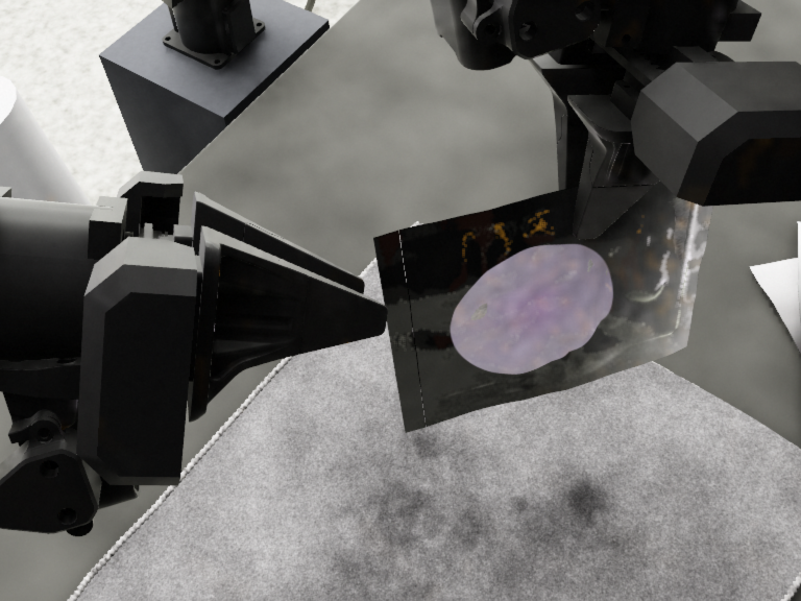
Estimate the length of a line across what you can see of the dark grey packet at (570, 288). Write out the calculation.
Physical size ~ 14.6 cm
Edges: (412, 328), (702, 256)
Size in the image = sqrt((702 - 412)**2 + (328 - 256)**2) = 299 px
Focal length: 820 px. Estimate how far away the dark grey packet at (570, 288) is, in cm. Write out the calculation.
Distance = focal length * physical size / size in the image = 820 * 14.6 / 299 = 40.0 cm
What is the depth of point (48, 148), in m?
0.73
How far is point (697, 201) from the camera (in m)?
0.24
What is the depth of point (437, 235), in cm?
34.4
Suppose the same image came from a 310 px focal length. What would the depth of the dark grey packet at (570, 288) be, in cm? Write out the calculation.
Distance = focal length * physical size / size in the image = 310 * 14.6 / 299 = 15.1 cm
